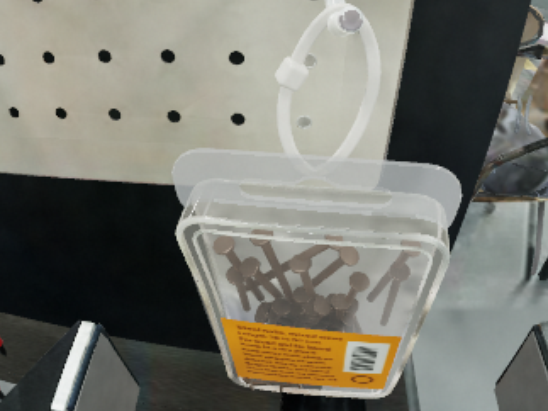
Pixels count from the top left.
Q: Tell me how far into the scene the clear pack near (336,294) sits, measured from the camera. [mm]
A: ~113 mm
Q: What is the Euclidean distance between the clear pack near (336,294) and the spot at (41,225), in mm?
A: ~307 mm
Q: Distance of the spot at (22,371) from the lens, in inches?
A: ~16.2 in
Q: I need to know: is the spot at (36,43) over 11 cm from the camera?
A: Yes
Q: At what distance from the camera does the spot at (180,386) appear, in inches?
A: ~16.3 in
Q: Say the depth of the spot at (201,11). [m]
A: ~0.164 m
